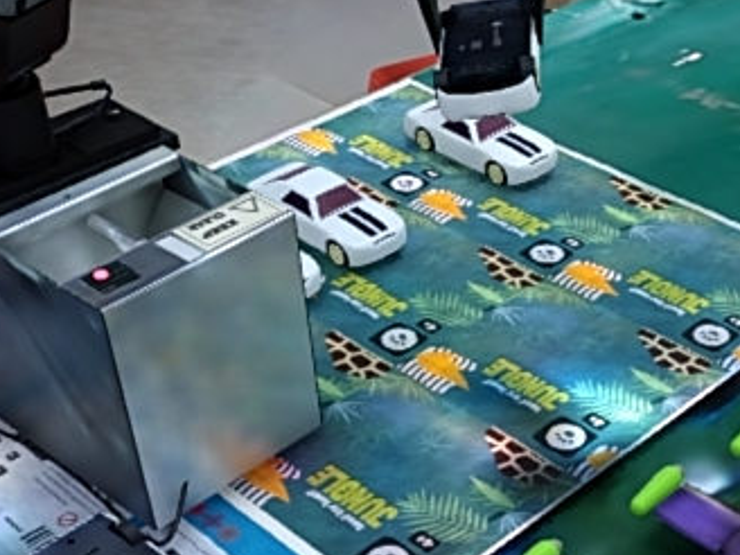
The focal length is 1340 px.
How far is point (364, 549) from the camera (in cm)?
71.9
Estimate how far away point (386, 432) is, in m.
0.794
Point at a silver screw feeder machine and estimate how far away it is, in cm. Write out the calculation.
Position in the image: (197, 283)
Opposite edges: (80, 183), (217, 491)
Size in the image = sqrt((217 - 80)^2 + (491 - 183)^2) = 337 px
True size: about 17.9 cm
Depth = focal length * true size / size in the image = 1340 * 17.9 / 337 = 71.2 cm
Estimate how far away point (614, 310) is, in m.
0.892
